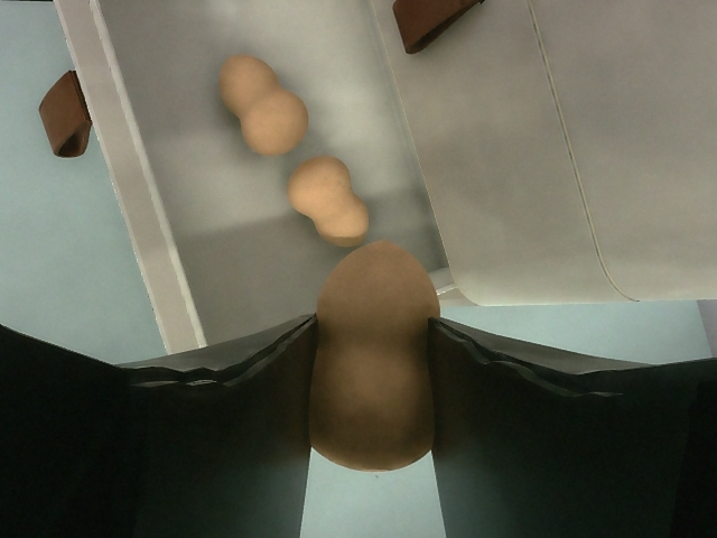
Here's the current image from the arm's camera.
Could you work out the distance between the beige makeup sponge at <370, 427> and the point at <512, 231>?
Approx. 11.3 centimeters.
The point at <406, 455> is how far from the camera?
Approx. 8.3 centimeters.
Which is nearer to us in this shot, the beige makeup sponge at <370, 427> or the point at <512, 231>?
The beige makeup sponge at <370, 427>.
